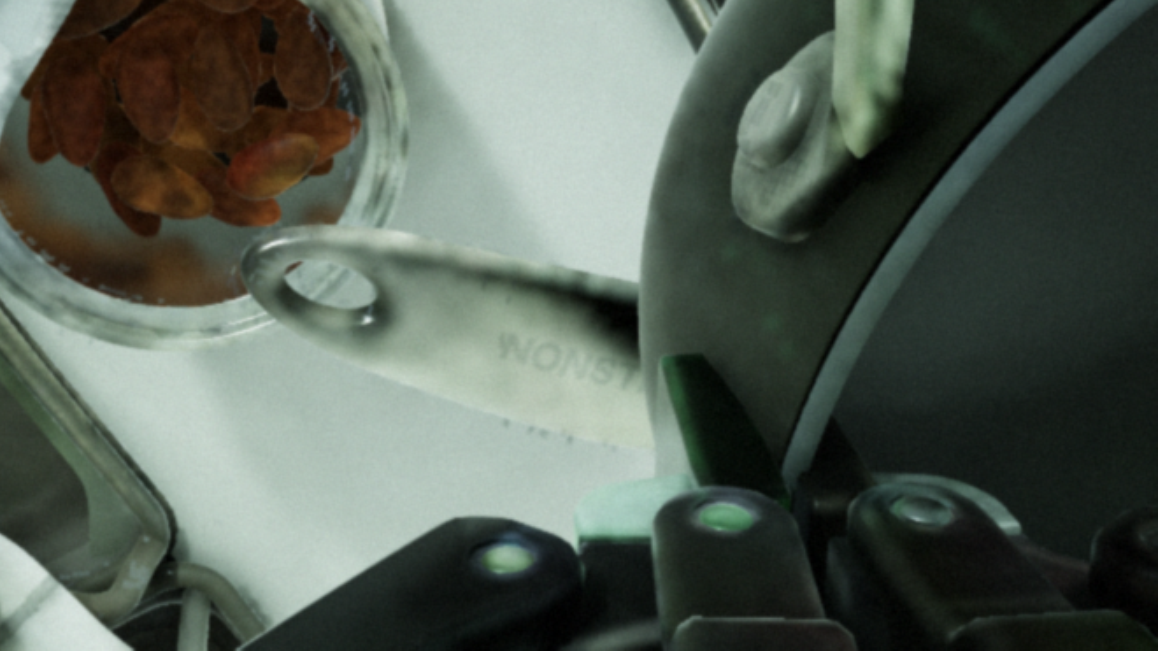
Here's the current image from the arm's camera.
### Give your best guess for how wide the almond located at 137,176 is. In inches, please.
0.4 in

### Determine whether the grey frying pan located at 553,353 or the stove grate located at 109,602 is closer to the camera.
the grey frying pan

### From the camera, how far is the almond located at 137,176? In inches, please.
11.9 in

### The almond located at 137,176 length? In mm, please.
21 mm

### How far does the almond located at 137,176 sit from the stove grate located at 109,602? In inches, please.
4.3 in

